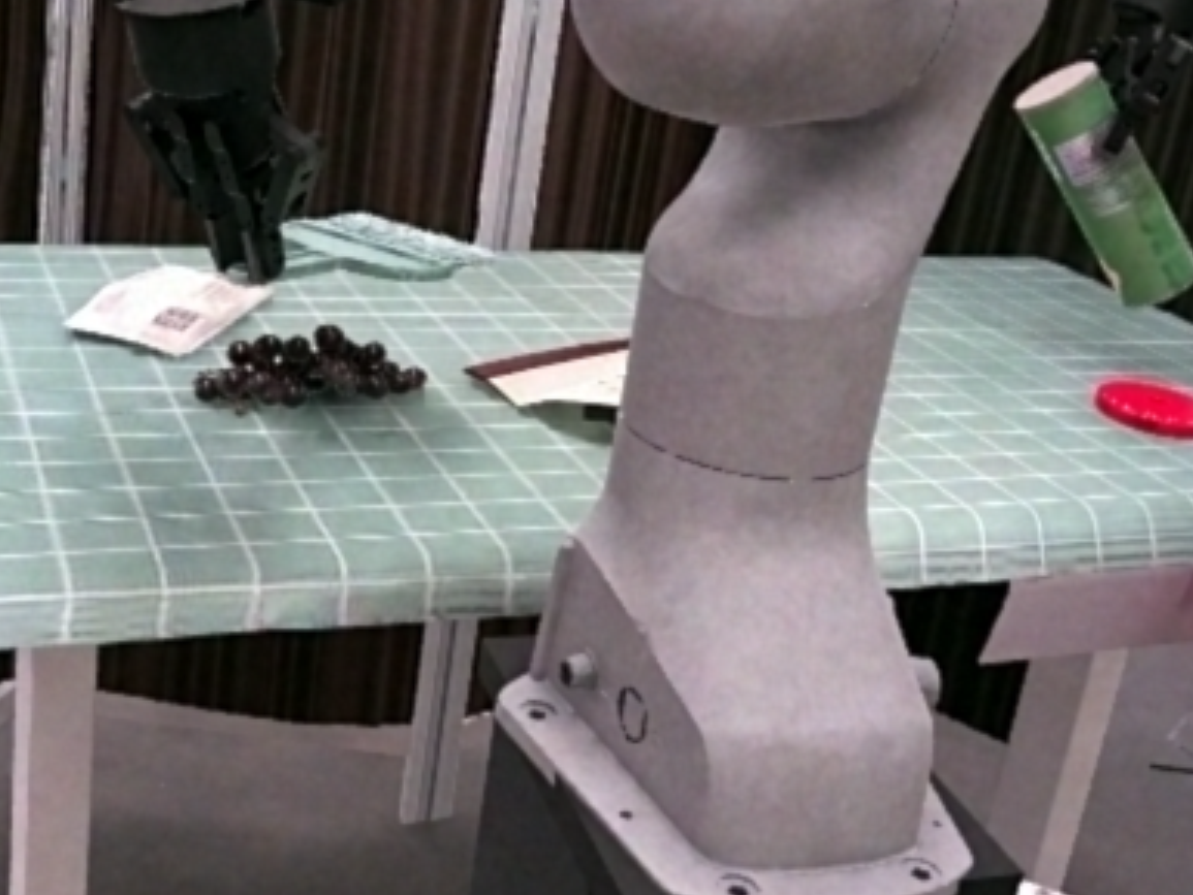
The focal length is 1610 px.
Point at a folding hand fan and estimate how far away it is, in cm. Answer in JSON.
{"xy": [574, 379], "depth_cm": 115.7}
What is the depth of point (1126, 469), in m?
1.165
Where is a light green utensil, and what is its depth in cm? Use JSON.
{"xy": [416, 249], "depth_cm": 102.0}
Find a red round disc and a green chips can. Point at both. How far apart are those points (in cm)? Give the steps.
Red round disc: at (1188, 422), depth ≈ 124.1 cm
Green chips can: at (1089, 187), depth ≈ 132.6 cm
Offset across the image ≈ 19.7 cm
Depth offset = 132.6 − 124.1 = 8.5 cm
Straight-line distance = √(offset across the image² + depth offset²) = √(19.7² + 8.5²) = 21.5 cm
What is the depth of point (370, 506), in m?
0.932
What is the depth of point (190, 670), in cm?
177.6
